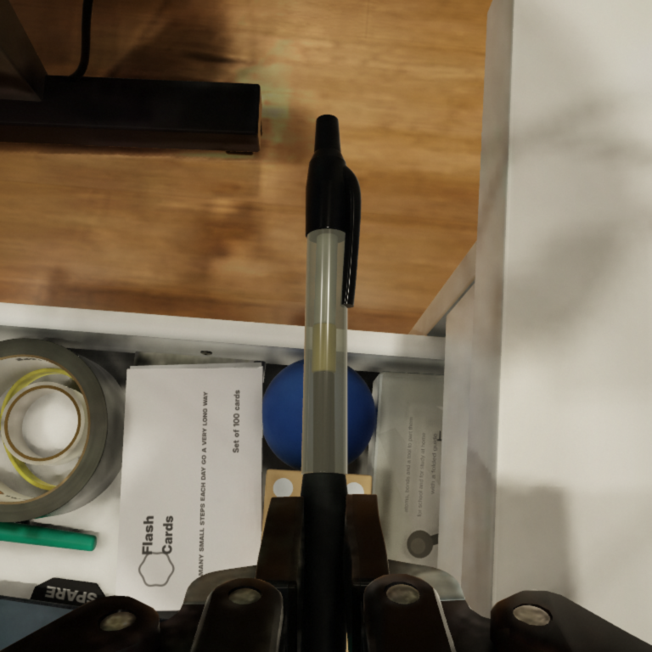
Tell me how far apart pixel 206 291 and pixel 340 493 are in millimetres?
829

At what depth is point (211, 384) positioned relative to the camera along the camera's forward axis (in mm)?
395

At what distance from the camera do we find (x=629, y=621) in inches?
6.78

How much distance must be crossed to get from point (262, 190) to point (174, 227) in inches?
5.28

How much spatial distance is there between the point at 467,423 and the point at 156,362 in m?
0.215

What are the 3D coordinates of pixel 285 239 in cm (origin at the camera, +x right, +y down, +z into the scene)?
(-5.6, -12.0, 97.7)

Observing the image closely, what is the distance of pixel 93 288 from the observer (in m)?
0.952

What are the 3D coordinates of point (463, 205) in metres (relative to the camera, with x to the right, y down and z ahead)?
(0.196, -0.171, 0.997)

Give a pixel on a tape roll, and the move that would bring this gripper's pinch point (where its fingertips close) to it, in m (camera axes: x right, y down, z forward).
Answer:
[39, 389], offset (-0.166, -0.009, 0.254)

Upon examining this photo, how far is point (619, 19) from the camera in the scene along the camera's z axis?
208 millimetres

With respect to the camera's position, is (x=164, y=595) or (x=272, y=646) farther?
(x=164, y=595)

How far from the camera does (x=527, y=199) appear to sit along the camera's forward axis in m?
0.195

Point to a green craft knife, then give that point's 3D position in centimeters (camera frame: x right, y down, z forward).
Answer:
(42, 535), at (-16.2, 11.9, 39.9)

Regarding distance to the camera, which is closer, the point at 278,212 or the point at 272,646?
the point at 272,646

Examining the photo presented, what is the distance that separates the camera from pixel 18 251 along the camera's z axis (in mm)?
959

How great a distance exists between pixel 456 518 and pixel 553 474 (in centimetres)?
11.6

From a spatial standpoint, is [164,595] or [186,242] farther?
[186,242]

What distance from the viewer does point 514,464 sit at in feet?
0.588

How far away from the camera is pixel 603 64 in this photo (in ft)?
0.672
